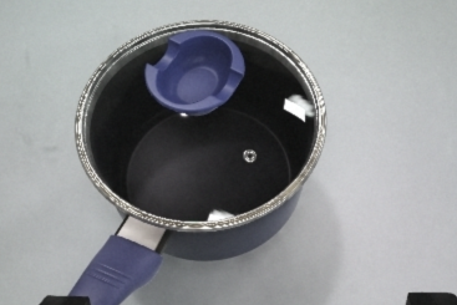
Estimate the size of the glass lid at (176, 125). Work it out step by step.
Physical size ≈ 16.5 cm
Edge pixels: (74, 125), (325, 125)
Apparent size = 325 - 74 = 251 px
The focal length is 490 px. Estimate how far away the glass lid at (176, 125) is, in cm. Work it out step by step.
Depth = focal length × physical size / apparent size = 490 × 16.5 / 251 = 32.2 cm
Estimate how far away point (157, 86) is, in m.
0.28
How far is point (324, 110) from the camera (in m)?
0.32
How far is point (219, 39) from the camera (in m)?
0.29
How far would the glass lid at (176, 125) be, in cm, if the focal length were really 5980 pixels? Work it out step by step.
Depth = focal length × physical size / apparent size = 5980 × 16.5 / 251 = 393.1 cm
